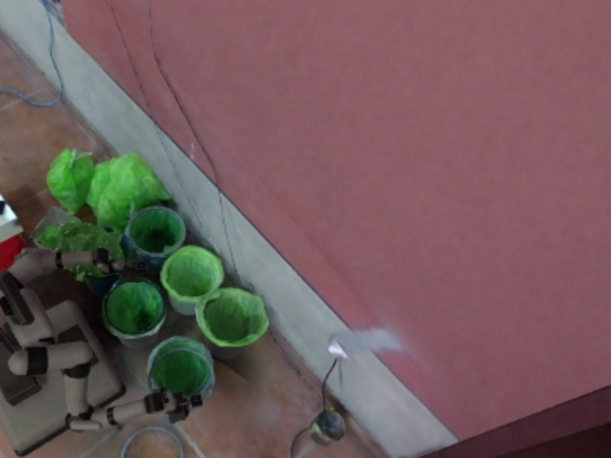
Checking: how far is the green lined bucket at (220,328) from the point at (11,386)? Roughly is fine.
About 0.9m apart.
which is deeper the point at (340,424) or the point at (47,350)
It would be the point at (340,424).
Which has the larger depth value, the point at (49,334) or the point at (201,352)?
The point at (201,352) is further away.
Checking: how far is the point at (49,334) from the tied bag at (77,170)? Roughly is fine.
Close to 1.2m.
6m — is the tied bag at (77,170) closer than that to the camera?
yes
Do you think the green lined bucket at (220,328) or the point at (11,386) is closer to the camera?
It's the point at (11,386).
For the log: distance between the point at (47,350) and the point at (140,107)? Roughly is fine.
1.1m or so.
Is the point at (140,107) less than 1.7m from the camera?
no
